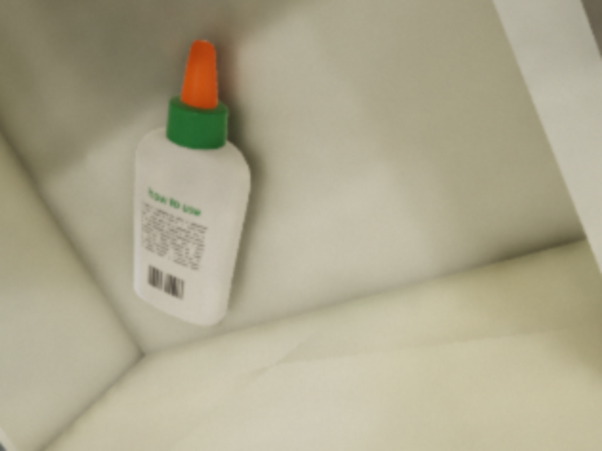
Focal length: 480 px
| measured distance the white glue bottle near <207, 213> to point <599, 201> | 16.6 cm |
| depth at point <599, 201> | 9.4 cm |
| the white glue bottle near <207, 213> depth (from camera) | 22.5 cm |
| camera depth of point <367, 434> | 14.5 cm |
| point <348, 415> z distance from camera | 15.8 cm |
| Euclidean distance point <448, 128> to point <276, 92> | 7.7 cm |
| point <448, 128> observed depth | 19.4 cm |
